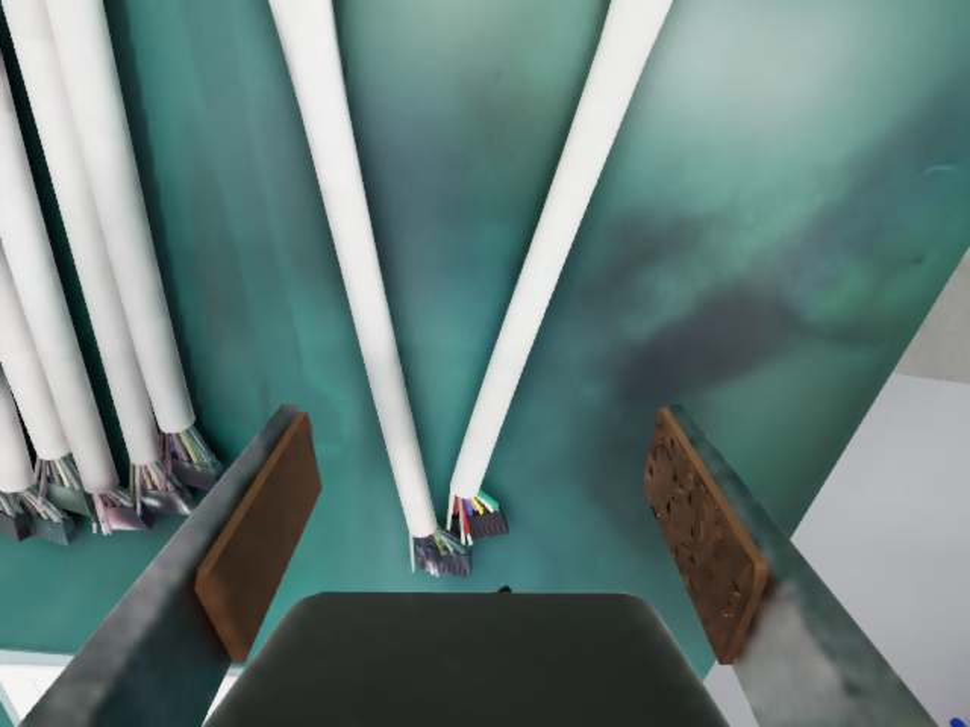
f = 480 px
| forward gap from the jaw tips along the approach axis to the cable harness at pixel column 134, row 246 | 0.05 meters. |
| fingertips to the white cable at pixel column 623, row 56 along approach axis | 0.05 meters. |
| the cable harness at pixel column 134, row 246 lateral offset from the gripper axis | Left: 0.11 meters. |
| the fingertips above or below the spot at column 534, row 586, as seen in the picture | Above. |
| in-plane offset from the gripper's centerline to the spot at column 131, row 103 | Left: 0.11 meters / up: 0.08 meters. |
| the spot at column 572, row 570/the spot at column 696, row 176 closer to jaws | The spot at column 696, row 176. |
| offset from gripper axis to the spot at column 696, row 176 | Right: 0.07 meters / up: 0.06 meters. |
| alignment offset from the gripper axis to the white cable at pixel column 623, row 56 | Right: 0.04 meters / up: 0.09 meters. |
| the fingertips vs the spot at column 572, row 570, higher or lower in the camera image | Higher. |
